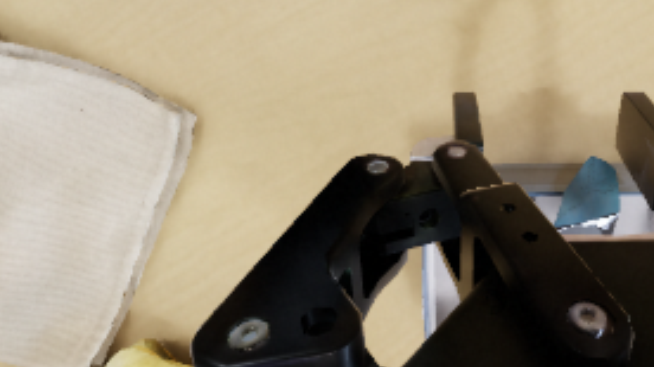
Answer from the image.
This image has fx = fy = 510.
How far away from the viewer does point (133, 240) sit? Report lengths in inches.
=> 15.5 inches
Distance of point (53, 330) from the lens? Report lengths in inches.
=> 17.1 inches
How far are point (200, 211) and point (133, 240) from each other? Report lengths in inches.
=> 1.7 inches
